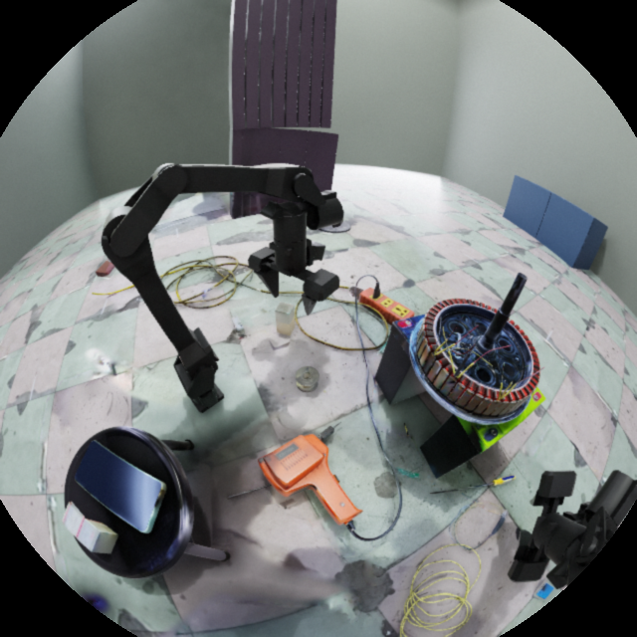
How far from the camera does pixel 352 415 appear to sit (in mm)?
473

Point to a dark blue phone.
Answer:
(111, 474)

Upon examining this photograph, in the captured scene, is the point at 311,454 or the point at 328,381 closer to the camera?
the point at 311,454

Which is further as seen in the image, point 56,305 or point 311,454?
point 56,305

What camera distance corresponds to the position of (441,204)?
1.743 metres

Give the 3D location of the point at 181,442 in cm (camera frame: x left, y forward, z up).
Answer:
(24.2, 36.4, -22.0)

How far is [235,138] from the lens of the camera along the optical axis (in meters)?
0.964

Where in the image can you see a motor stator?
[479, 387]

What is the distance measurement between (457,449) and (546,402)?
43.8 cm

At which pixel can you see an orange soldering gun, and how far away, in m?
(299, 468), 0.331 m

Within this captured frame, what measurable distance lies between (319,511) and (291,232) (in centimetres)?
46.0

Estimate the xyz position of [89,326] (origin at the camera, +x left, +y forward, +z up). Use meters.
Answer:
(0.780, 0.607, -0.029)

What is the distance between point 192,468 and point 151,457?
12.3cm

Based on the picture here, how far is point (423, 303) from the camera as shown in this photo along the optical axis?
0.748m

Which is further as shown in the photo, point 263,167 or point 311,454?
point 311,454

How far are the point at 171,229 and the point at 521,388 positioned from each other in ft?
5.071

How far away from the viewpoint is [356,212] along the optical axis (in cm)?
135.5

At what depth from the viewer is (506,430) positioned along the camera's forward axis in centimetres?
26.5

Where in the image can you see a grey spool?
(311, 381)

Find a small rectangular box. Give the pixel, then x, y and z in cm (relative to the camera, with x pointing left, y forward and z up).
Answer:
(286, 323), at (7.8, 60.2, -1.3)

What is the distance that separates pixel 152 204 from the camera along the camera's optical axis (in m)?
0.214

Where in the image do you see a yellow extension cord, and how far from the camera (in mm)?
[196, 265], 849 mm

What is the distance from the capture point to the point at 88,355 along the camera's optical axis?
1.713ft
